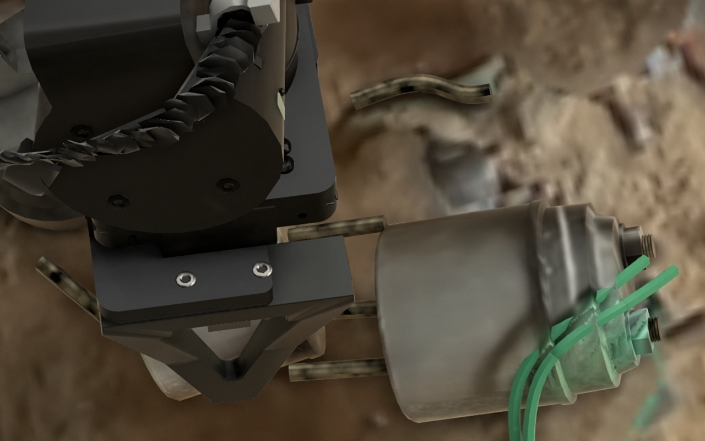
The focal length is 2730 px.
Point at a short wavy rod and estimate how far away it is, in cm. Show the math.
Position in the image: (419, 82)
Opposite edges: (349, 93), (490, 86)
Apparent size = √((490 - 349)² + (93 - 86)²) = 141 px
Actual size ≈ 4.6 cm
Depth = focal length × actual size / apparent size = 2730 × 4.6 / 141 = 89.1 cm
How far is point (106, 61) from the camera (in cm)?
59.1
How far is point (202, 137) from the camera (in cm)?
61.2
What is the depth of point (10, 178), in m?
0.631
